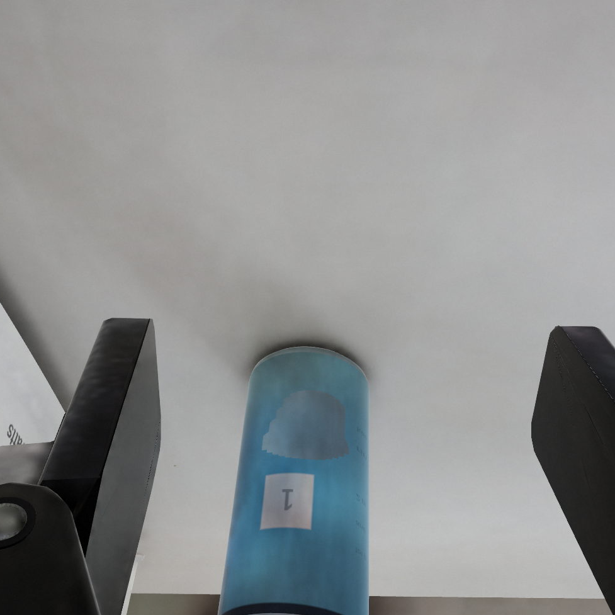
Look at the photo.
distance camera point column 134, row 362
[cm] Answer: 9.6
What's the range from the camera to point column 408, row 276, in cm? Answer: 35.2
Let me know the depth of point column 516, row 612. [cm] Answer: 97.0
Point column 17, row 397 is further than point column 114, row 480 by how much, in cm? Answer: 29.1
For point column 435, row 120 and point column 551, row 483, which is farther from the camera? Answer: point column 435, row 120
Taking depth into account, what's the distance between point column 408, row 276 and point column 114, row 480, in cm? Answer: 27.6
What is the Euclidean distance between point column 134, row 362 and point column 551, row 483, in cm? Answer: 6.1
